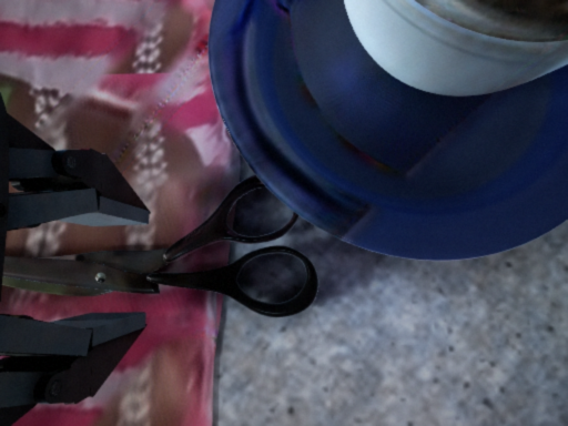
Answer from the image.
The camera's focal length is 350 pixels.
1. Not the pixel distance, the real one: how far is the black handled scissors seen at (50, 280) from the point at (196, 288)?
My estimate is 0.070m.
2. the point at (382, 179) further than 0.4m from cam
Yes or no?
no
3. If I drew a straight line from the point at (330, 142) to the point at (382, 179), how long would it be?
roughly 0.032m
